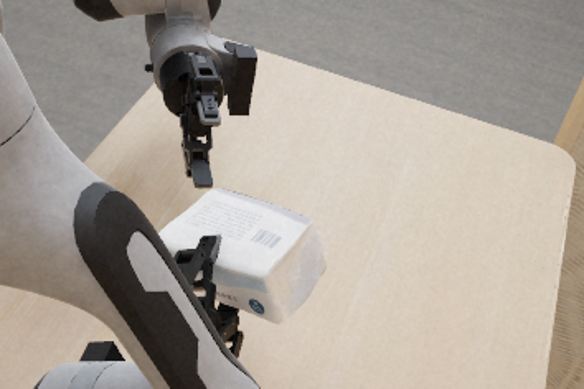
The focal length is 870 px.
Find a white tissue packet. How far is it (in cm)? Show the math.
Location: (289, 262)
Edges: (169, 222), (318, 280)
Apparent span = sqrt((318 - 169)^2 + (280 - 222)^2) = 160 px
Real span ≈ 16.9 cm
Depth = focal length * real span / apparent span = 870 * 16.9 / 160 = 91.9 cm
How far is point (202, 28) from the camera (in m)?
1.114
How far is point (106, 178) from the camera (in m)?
1.209
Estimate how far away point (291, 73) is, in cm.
149.6
